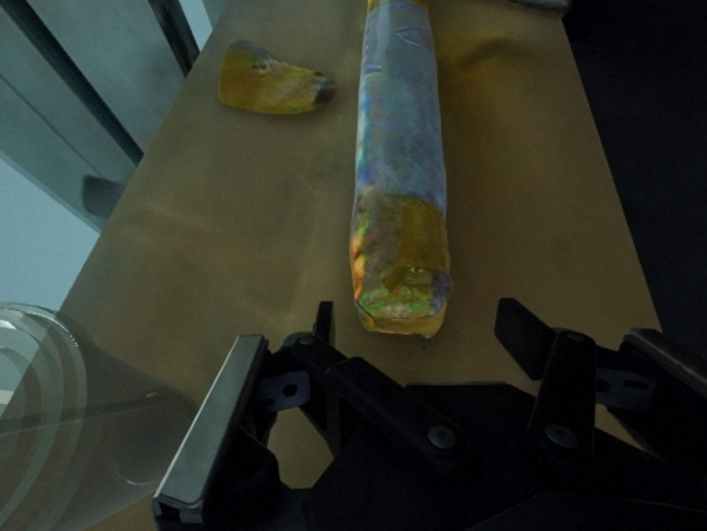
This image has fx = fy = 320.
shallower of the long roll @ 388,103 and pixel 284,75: long roll @ 388,103
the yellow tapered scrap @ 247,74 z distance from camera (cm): 34.3
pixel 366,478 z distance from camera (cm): 6.6
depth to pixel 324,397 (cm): 11.8
